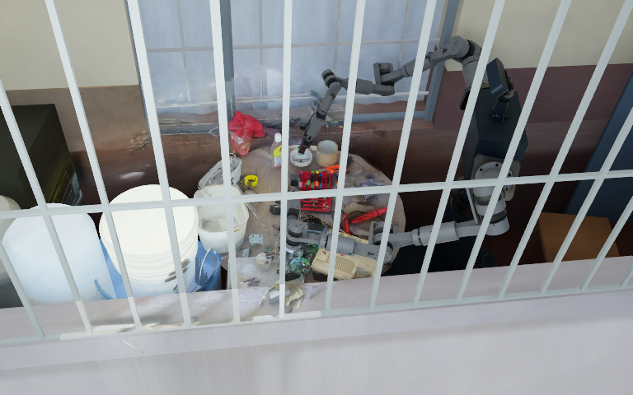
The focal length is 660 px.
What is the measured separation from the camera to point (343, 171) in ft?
5.40

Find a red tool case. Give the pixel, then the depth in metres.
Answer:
[324, 206], 2.605 metres

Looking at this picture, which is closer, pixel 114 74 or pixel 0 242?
pixel 0 242

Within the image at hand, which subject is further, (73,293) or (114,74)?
(114,74)

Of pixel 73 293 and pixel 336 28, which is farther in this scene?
pixel 336 28

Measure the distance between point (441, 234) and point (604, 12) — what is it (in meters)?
1.28

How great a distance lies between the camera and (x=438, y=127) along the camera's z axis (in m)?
2.96

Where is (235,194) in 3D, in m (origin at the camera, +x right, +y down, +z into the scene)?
(-0.305, -0.011, 2.490)

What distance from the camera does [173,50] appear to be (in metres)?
2.64

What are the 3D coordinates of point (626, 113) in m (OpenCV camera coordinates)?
(1.423, -0.384, 3.039)

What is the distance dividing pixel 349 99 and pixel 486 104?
937 mm

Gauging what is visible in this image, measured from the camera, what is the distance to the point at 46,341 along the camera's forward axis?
2008 millimetres

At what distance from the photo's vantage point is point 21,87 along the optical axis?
2.51 m

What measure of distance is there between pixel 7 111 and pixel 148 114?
0.29 m

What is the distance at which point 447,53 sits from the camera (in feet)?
8.14

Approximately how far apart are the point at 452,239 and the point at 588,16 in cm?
122.5

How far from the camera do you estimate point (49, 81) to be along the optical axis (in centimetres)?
250.2

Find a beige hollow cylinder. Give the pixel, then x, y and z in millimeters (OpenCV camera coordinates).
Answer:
[323, 153], at (29, -182, 2727)

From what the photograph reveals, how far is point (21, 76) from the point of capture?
8.105 feet
